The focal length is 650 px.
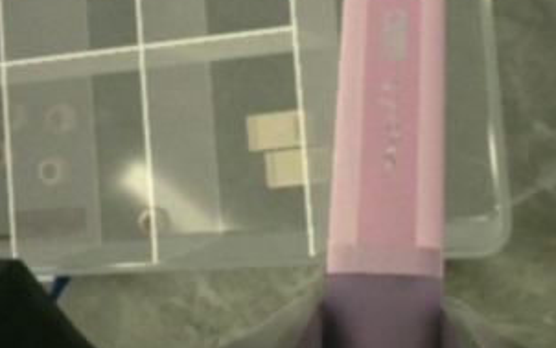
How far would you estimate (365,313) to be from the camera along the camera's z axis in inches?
5.04

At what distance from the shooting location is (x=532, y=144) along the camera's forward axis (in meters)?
0.195

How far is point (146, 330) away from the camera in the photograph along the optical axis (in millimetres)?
254

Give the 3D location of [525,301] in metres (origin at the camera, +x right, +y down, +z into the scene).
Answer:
(0.078, 0.041, 0.200)

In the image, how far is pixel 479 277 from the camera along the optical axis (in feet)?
0.674

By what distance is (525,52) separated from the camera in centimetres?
19.4

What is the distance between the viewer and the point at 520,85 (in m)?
0.195

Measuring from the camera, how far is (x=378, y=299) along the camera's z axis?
0.128 m

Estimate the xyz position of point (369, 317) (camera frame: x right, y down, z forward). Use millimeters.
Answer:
(18, 28, 128)

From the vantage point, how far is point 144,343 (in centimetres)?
25.4

